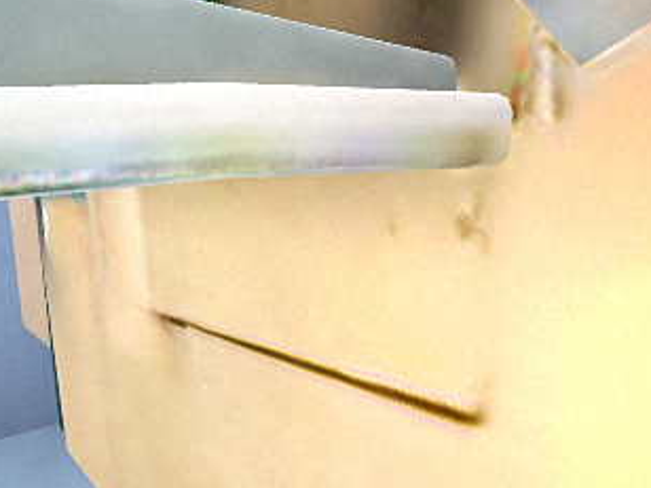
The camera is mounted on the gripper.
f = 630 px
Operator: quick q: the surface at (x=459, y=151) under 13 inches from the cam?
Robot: yes
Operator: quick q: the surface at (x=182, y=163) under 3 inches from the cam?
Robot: no
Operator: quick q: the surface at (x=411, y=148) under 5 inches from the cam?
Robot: no
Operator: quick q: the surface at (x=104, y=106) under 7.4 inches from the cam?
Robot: yes
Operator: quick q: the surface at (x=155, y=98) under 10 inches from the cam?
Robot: yes
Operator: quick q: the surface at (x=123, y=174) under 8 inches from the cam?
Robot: yes
